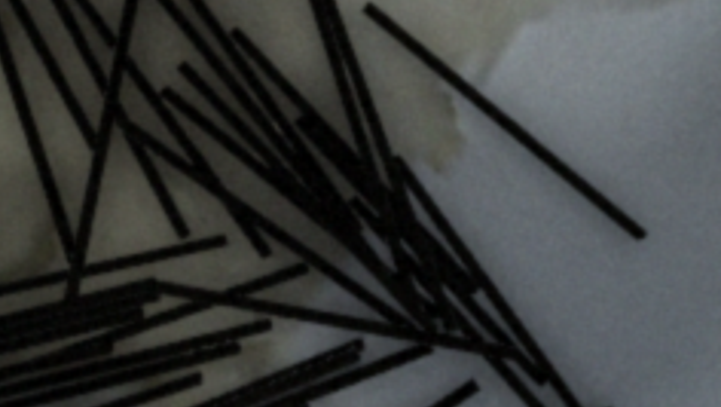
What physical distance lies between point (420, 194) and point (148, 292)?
9.3cm

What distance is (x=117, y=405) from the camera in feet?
0.55

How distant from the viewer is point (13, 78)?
0.15 m

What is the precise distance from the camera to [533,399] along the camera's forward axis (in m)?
0.17

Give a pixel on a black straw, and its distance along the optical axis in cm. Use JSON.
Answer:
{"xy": [313, 393], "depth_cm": 17.0}

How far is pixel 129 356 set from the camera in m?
0.17

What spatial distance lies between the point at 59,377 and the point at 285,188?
96 millimetres

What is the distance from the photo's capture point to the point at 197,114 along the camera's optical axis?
0.519 ft

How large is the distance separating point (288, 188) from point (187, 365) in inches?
2.58

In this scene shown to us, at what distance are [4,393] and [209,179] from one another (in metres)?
0.10

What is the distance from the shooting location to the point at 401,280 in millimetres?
164

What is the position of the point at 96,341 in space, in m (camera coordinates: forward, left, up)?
(0.164, 0.087, -0.043)

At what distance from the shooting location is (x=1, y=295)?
0.16m

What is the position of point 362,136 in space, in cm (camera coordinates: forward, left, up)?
(16.0, 0.1, 2.2)

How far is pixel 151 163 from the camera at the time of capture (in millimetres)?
160
